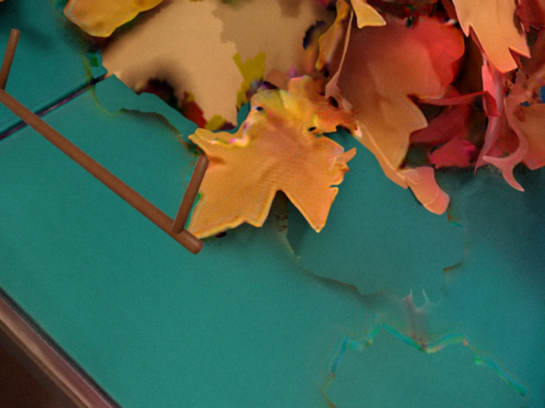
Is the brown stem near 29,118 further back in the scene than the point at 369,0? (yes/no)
No
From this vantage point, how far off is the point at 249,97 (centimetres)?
33.2
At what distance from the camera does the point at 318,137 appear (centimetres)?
31.9
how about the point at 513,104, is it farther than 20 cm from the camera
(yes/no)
Yes
